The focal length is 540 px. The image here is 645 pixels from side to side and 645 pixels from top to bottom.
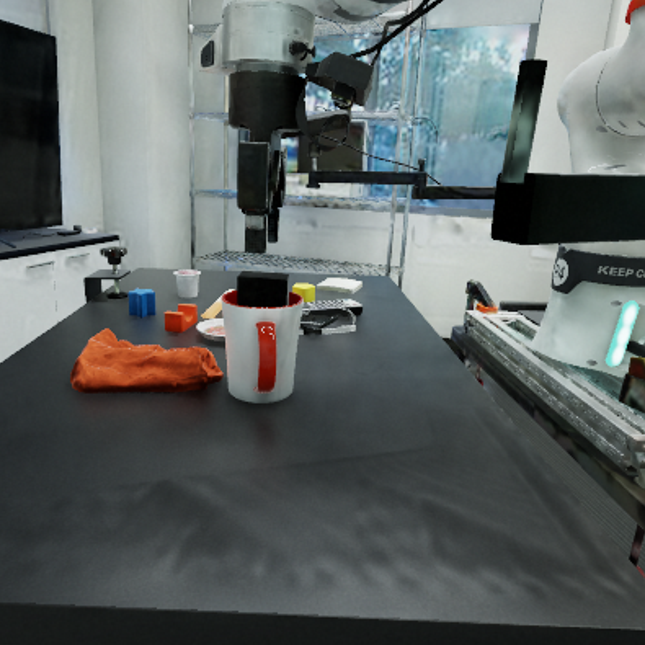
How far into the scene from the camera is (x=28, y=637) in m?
0.312

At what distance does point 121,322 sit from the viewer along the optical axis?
83.7 centimetres

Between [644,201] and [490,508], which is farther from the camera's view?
[490,508]

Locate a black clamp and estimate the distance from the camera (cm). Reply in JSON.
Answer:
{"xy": [92, 291], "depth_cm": 96.9}

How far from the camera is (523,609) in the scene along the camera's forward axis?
33.6cm

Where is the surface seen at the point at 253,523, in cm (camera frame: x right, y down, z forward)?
(-5.1, 14.7, 39.2)

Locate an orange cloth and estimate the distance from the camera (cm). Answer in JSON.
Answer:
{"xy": [152, 371], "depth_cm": 60.1}

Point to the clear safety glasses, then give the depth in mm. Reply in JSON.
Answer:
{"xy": [320, 312], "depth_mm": 879}

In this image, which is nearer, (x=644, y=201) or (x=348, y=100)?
(x=644, y=201)

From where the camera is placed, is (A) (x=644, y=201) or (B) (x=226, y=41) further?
(B) (x=226, y=41)

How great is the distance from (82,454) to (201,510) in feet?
0.452

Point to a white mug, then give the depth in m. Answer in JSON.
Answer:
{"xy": [270, 346], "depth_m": 0.525}

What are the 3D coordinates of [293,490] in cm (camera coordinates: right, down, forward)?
(-2.5, 13.6, 43.5)

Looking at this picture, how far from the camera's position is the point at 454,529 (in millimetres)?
404

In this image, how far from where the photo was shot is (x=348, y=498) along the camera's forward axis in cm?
43.0

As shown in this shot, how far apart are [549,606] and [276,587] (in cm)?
16.6

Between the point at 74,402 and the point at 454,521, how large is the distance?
0.397 metres

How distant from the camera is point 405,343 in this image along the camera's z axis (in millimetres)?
813

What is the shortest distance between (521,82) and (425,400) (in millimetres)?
460

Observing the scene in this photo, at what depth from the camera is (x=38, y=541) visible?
0.355m

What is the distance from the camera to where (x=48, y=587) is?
1.045 feet
